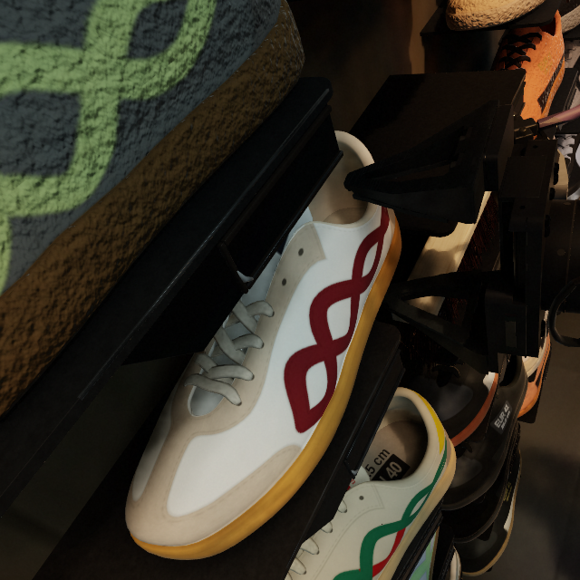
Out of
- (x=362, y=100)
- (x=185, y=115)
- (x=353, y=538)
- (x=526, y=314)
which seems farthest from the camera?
(x=362, y=100)

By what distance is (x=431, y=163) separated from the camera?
0.892 ft

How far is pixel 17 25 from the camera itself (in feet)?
0.391

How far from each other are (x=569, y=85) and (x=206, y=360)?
0.682 meters

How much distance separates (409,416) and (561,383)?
3.495 ft

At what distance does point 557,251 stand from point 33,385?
0.733ft

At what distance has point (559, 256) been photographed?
0.242 m

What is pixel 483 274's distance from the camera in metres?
0.338

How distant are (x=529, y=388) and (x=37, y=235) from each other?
1.128m

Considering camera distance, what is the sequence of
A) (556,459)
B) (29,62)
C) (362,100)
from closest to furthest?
(29,62), (362,100), (556,459)

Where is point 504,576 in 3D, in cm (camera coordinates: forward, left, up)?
(108.4, -44.6, -59.7)

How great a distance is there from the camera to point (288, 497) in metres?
0.256

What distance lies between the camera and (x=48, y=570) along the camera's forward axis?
27.9cm

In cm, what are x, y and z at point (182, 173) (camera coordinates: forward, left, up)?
(16.1, 3.3, 3.6)

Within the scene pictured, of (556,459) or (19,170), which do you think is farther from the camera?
(556,459)

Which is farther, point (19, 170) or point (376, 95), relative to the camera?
point (376, 95)

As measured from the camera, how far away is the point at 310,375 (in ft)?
0.858

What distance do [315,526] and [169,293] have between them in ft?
0.565

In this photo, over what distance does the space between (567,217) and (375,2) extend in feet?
1.084

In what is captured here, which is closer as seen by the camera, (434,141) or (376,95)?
(434,141)

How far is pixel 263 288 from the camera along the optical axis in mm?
264

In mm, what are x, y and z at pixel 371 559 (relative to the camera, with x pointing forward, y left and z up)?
(359, -56, -186)

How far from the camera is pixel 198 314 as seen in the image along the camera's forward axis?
0.155m
